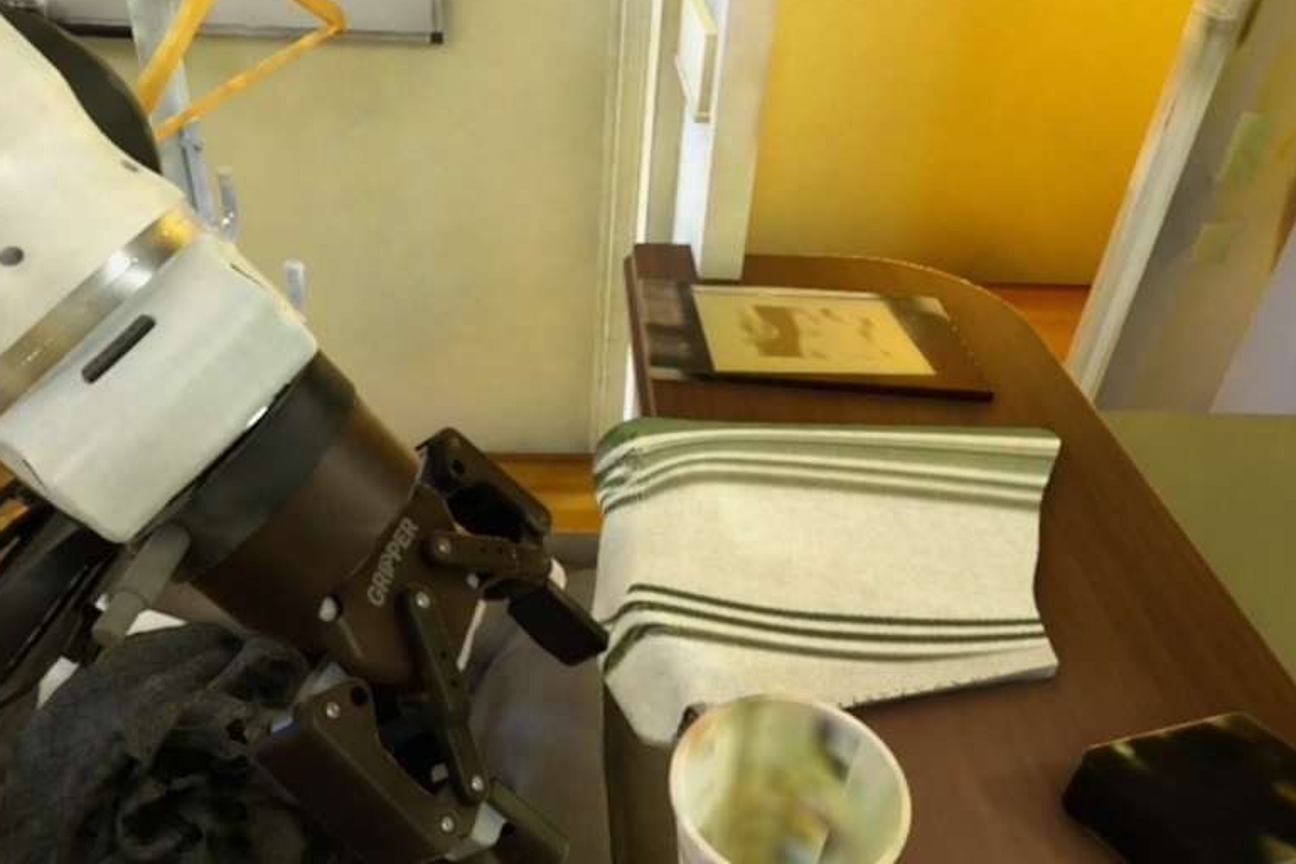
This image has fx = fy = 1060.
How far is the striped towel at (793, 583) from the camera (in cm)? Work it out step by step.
Actual span ≈ 25.9 cm
Edges: (596, 582), (1032, 585)
Span in pixels = √((1032 - 596)² + (585 - 582)²) = 436 px
Distance from the camera = focal length × actual span / span in pixels = 1060 × 25.9 / 436 = 63.0 cm
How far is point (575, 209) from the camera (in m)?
2.14
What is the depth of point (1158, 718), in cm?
56.5
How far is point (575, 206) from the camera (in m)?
2.13
